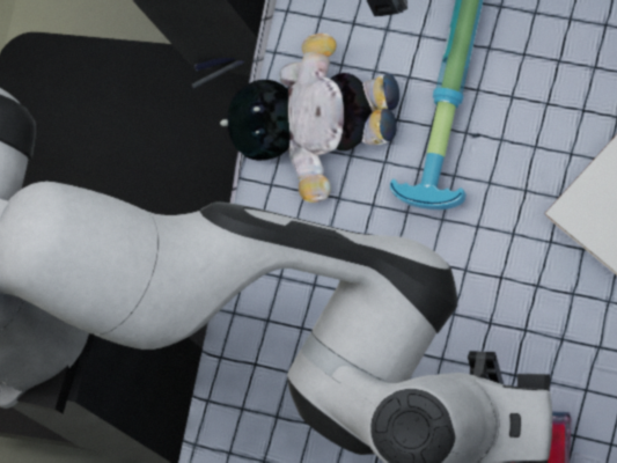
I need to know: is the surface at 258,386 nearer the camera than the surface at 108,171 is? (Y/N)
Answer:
Y
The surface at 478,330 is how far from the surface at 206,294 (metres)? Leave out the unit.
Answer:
0.6
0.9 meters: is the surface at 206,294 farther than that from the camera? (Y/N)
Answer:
Y
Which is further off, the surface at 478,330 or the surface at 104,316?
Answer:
surface at 478,330
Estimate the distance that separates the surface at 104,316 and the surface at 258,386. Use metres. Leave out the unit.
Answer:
0.6
